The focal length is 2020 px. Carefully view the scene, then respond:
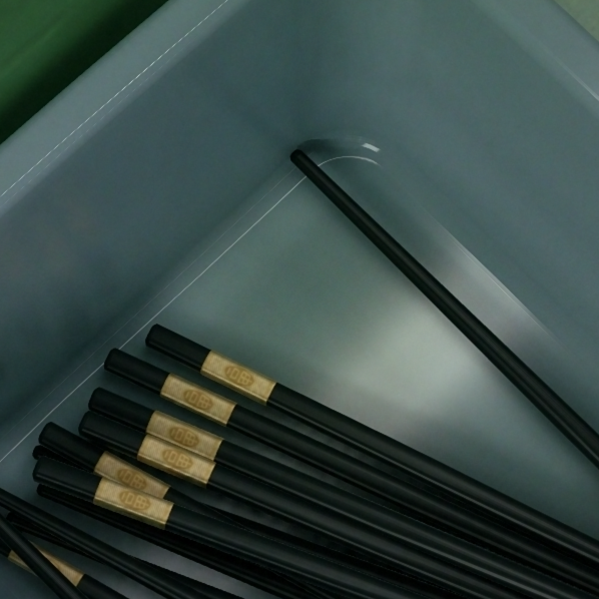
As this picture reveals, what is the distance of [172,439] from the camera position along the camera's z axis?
1.744 ft

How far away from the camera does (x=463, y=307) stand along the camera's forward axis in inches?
21.35

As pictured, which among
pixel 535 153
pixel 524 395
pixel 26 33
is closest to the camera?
pixel 26 33

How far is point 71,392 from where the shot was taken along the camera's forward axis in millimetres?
547

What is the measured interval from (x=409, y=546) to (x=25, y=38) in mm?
164

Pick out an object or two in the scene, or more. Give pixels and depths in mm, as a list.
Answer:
- black chopstick [320,421]: 536 mm

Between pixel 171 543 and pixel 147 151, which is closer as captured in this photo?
pixel 147 151

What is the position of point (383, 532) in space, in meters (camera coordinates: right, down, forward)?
(0.022, 0.060, 0.524)

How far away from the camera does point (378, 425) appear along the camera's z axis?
544 millimetres

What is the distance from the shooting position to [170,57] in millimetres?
475

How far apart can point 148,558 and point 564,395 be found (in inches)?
4.71

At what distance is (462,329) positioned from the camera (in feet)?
1.777

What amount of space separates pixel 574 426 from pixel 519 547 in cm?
3.6

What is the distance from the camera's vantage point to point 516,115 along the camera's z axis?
0.498 meters

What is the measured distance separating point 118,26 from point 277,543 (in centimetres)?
13.8

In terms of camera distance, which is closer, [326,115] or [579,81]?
[579,81]

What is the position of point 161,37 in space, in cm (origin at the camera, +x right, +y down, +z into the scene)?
(-3.2, -6.1, 47.5)

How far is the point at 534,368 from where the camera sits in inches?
21.52
